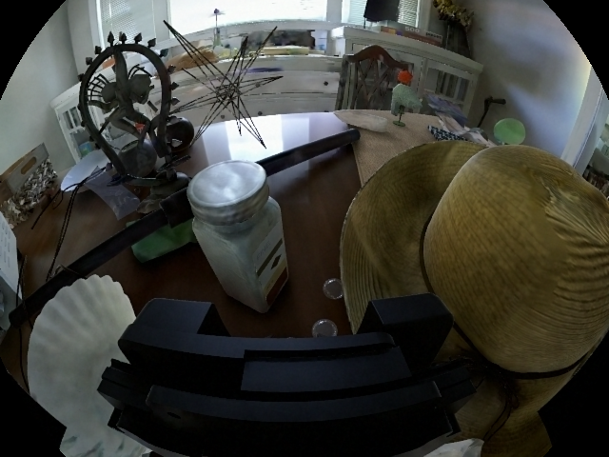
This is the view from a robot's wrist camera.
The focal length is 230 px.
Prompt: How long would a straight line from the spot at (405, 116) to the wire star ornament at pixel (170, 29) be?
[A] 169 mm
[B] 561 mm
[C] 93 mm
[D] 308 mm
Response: [B] 561 mm

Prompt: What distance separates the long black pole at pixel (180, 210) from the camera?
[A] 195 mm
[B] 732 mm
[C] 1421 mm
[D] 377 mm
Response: [A] 195 mm

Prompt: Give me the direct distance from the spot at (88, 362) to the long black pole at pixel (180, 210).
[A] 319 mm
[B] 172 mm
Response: [B] 172 mm

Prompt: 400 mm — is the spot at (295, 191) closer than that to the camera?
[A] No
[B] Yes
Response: [B] Yes

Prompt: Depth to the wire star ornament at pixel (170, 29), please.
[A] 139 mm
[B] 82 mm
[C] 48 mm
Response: [A] 139 mm

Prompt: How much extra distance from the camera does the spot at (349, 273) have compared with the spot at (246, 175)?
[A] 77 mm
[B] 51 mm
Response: [B] 51 mm

